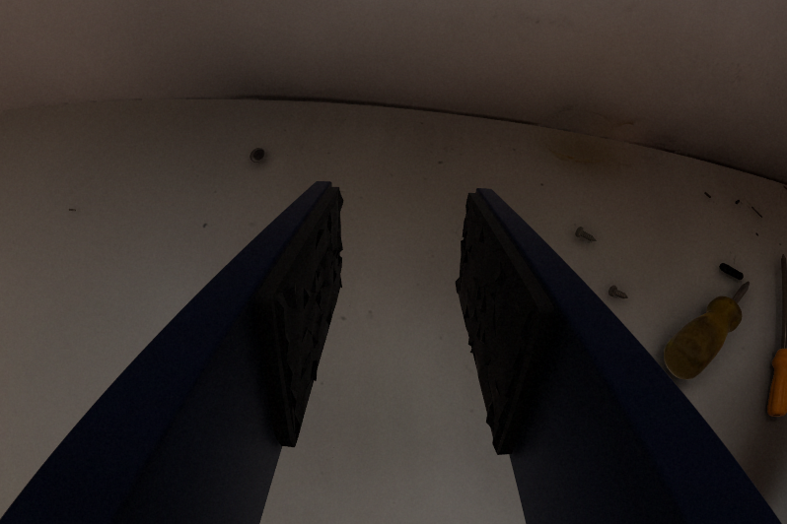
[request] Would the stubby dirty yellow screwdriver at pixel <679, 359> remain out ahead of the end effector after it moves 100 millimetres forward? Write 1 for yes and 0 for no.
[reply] 0
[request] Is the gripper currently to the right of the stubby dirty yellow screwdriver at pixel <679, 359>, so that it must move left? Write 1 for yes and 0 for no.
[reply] 0
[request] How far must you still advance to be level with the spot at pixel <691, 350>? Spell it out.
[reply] fifty-four millimetres
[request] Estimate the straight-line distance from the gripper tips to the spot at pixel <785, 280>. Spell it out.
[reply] three hundred twenty millimetres
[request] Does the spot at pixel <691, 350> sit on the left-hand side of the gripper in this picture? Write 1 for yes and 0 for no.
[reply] 0
